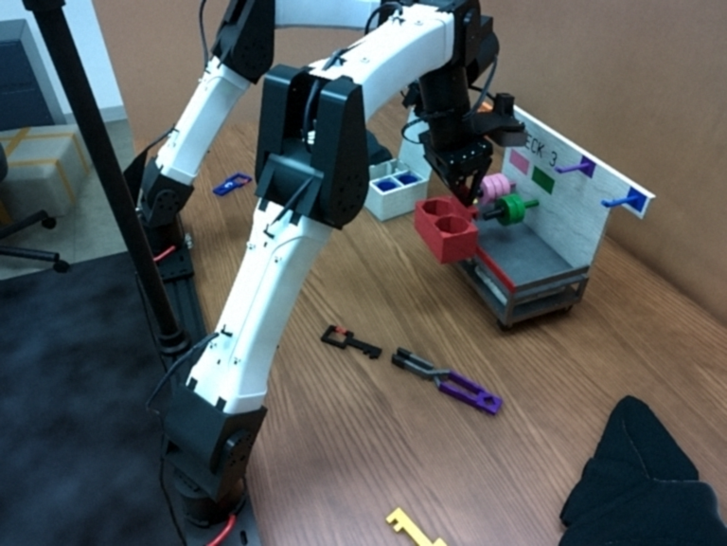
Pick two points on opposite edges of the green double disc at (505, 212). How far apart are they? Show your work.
Real span: about 4.6 cm
Endpoints: (503, 196), (508, 225)
Apparent span = sqrt((508 - 503)^2 + (225 - 196)^2) = 29 px
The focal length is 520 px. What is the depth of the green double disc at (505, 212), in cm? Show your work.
Distance from the camera = focal length * real span / apparent span = 520 * 4.6 / 29 = 82.5 cm
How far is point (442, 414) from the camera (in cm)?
67.7
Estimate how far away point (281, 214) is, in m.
0.459
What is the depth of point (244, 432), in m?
0.492
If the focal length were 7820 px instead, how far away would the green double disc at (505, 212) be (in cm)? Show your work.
Distance from the camera = focal length * real span / apparent span = 7820 * 4.6 / 29 = 1240.4 cm
